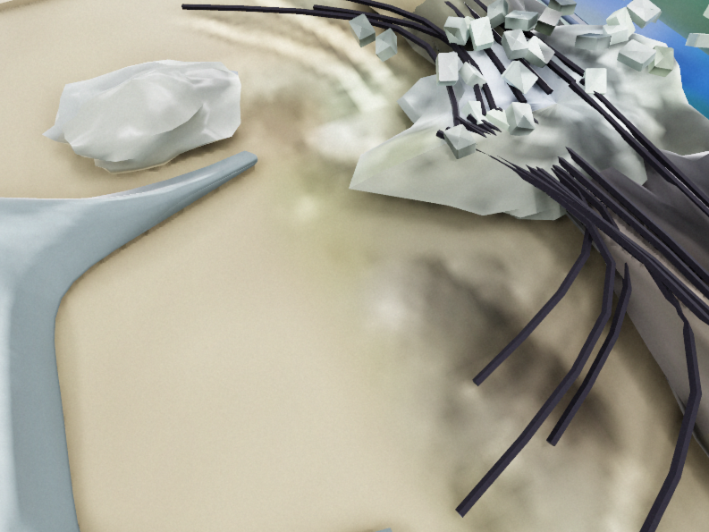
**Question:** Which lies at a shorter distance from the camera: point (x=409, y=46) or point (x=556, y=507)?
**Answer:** point (x=556, y=507)

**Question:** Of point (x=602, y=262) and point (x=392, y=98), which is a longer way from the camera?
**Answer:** point (x=392, y=98)

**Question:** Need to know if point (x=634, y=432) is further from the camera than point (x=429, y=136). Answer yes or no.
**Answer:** no

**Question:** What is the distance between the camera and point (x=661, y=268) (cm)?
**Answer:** 15.6

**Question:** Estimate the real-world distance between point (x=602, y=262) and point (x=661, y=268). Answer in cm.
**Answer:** 2.4

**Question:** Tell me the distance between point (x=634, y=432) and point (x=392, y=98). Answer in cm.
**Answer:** 16.8

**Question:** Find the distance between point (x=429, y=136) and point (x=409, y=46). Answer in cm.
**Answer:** 8.7

